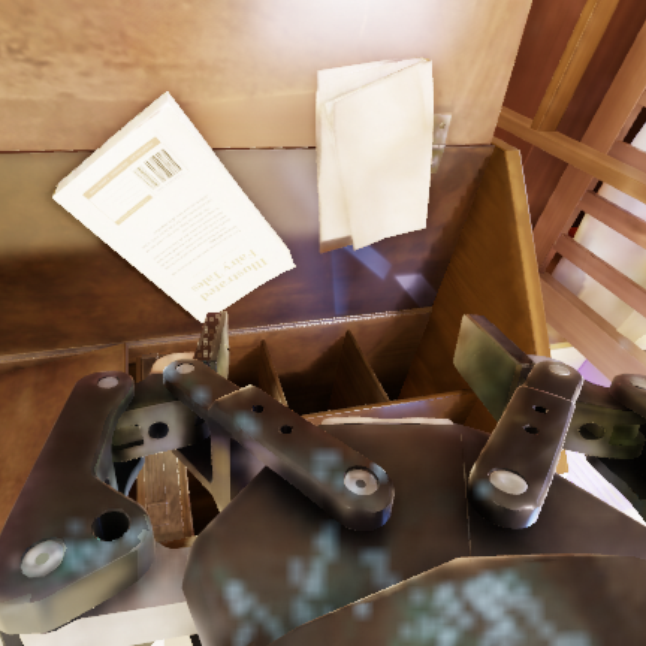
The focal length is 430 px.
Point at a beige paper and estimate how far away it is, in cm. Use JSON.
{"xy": [383, 102], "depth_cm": 39.1}
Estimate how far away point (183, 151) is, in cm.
35.6
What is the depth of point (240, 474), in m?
0.100
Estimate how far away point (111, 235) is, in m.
0.397
